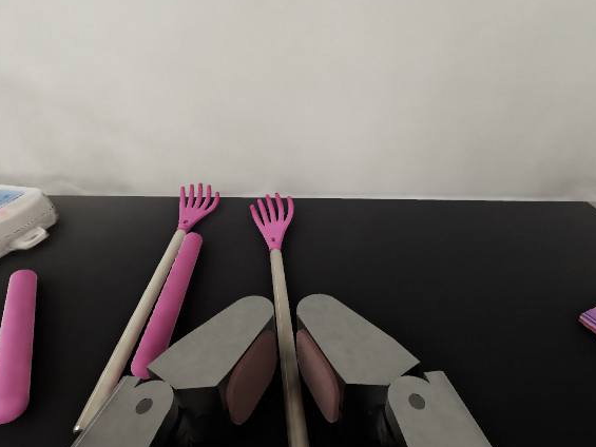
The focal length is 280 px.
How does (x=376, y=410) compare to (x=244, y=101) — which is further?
(x=244, y=101)

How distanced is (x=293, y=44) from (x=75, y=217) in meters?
0.255

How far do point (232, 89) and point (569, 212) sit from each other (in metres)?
0.313

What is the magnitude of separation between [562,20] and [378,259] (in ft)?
0.705

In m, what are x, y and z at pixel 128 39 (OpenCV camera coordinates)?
(-0.150, -0.162, 0.246)

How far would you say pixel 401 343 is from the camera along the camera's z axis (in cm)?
14.9

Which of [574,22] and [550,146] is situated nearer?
[574,22]

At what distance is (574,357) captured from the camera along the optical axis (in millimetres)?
139

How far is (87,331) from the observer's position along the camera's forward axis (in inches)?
6.42

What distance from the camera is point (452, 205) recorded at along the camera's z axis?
0.256 m

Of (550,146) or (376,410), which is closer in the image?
(376,410)

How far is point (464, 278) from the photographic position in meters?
0.184

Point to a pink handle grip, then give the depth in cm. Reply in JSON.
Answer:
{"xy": [4, 386], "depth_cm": 12.5}

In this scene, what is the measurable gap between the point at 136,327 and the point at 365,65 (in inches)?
9.89

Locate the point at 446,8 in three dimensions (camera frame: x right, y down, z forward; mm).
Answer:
(109, -157, 206)

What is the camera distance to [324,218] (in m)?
0.247

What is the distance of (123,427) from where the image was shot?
0.083m

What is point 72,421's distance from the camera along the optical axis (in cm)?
12.5
